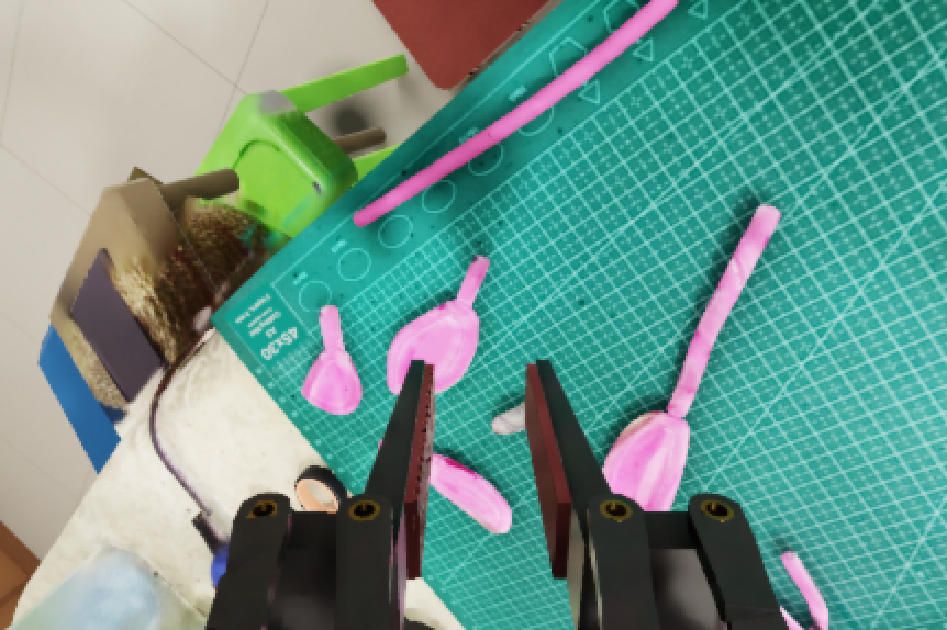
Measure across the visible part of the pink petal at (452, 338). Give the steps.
Real size ~ 2.9 cm
Edge pixels: (426, 312), (472, 358)
Size in the image = sqrt((472 - 426)**2 + (358 - 312)**2) = 65 px
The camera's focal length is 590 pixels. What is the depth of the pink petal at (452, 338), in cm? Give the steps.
Depth = focal length * real size / size in the image = 590 * 2.9 / 65 = 26.3 cm
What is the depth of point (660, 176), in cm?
21.4
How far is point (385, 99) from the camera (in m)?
1.011
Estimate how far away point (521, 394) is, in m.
0.268
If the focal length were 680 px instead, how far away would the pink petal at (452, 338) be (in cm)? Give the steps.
Depth = focal length * real size / size in the image = 680 * 2.9 / 65 = 30.3 cm
